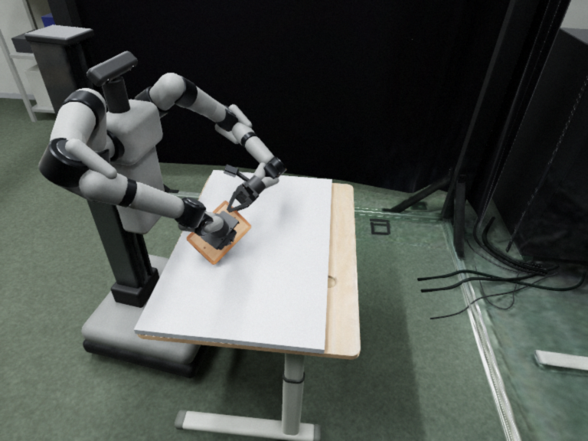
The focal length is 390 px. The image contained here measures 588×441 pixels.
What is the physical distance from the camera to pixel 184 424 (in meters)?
1.42

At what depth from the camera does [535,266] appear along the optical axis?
2.12m

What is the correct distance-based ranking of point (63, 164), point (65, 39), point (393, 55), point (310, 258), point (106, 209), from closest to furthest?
point (63, 164)
point (65, 39)
point (310, 258)
point (106, 209)
point (393, 55)

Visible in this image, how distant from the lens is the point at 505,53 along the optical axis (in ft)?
5.84

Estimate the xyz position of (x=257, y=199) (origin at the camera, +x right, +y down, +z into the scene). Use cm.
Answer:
(-13.8, -8.0, 150.1)

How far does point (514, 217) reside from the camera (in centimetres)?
224.9

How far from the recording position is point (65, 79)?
3.509ft

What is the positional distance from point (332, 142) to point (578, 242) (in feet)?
4.61

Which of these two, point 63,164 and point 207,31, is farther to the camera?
point 207,31

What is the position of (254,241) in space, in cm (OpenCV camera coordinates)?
(-13.1, 7.0, 131.3)

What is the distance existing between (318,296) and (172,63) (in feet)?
5.41

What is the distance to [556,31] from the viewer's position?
1.54 metres

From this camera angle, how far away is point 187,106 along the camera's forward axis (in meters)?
1.30

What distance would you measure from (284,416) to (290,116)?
1.58m

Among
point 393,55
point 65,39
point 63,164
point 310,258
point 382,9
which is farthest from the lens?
point 393,55

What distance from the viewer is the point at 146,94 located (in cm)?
123.9

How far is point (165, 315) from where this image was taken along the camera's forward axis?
3.508 feet

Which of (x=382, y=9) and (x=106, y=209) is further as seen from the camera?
(x=382, y=9)

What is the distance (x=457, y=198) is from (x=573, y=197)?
0.52m

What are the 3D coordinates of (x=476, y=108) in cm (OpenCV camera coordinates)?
(92.0, -56.5, 199.1)

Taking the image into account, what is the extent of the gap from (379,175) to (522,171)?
2.567 feet

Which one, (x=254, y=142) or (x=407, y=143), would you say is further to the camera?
(x=407, y=143)

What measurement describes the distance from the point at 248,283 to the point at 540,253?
174.6 cm
